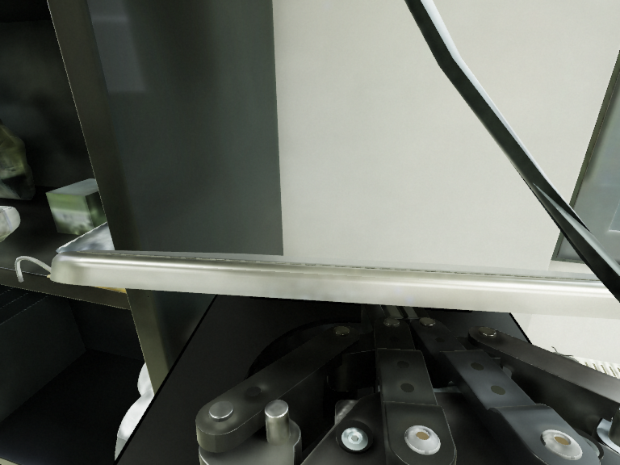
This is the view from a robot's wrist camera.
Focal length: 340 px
Measure the straight-line distance from the surface at <3, 233> to the surface at <306, 407>. Reply in plain English.
Answer:
The straight-line distance between the surface at <3, 233> and the surface at <306, 407> is 45.2 centimeters.
Tell me: the surface at <23, 379> or the surface at <267, 21>, which is nearer the camera? Reply in plain English.
Answer:
Of the surface at <23, 379> and the surface at <267, 21>, the lower depth value goes to the surface at <267, 21>.
Find out if the surface at <20, 173> is farther than 93 centimeters from the camera
(yes/no)
Answer:
no
How much distance separates the camera from the surface at <606, 398>? Reply in plain English.
Answer:
The depth at the surface at <606, 398> is 8.9 centimeters.
How far does the surface at <359, 103> sit from the surface at <606, 398>? Reply in plain English.
Answer:
From the surface at <606, 398> to the surface at <359, 103> it is 45.1 centimeters.
Out of the surface at <3, 233> and the surface at <306, 407>, which one is the farther away? Reply in plain English.
Answer:
Looking at the surface at <3, 233> and the surface at <306, 407>, the one further back is the surface at <3, 233>.
In this picture, how far from the camera is the surface at <359, 103>? Reply in plain English.
Answer:
Looking through the camera, the surface at <359, 103> is about 48.1 centimeters away.
